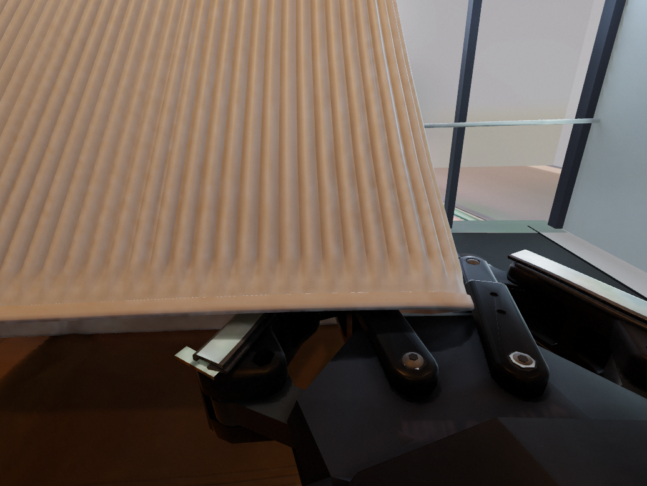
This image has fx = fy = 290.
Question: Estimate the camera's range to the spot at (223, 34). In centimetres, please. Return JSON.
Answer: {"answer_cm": 11.4}

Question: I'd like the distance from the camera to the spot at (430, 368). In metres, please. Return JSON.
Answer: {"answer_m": 0.068}

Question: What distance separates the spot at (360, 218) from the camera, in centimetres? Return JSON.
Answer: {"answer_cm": 8.7}

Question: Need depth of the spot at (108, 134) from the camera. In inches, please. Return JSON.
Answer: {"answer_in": 3.8}

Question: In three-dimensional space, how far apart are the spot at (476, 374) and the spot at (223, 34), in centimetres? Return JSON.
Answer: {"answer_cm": 14.6}

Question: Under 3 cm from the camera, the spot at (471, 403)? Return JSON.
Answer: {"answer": false}

